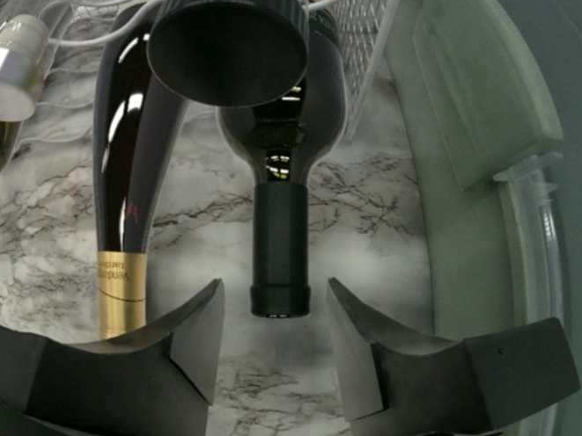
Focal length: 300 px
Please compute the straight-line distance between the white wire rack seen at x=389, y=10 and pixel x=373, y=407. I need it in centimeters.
13.8 cm.

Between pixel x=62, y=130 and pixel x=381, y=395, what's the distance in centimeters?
30.3 cm.

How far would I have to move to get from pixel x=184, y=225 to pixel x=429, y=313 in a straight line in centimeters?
17.6 cm.

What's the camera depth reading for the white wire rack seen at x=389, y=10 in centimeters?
9.4 cm.

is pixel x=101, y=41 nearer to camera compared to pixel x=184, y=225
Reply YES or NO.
YES.

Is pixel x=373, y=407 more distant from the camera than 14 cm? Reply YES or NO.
NO.

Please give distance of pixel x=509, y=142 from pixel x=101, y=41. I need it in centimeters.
17.8 cm.

